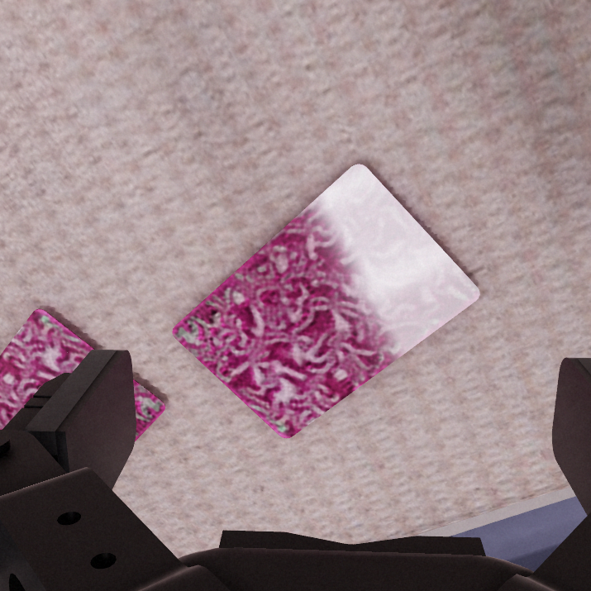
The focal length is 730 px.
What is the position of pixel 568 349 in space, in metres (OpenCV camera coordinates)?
(0.087, 0.017, 0.230)

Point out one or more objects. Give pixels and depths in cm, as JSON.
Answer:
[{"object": "pink card", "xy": [348, 242], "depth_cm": 22.2}]

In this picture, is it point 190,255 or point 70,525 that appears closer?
point 70,525

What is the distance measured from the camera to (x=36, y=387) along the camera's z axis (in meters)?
0.26

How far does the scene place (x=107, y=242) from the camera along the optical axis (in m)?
0.24

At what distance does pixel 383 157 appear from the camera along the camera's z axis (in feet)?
0.70

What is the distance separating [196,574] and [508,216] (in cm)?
17.3

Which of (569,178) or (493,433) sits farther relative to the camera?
(493,433)

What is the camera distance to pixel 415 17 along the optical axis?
0.20 metres

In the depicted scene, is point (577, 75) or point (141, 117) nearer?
point (577, 75)

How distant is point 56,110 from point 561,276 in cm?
16.2

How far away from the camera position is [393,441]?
25.4 centimetres

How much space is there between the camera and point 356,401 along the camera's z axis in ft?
0.82

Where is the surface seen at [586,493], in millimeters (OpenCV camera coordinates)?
(51, 35, 127)

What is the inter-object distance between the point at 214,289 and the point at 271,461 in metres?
0.07

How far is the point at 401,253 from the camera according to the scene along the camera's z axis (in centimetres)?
22.1

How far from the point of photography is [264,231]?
0.23 metres

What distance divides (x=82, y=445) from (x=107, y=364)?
0.068 ft
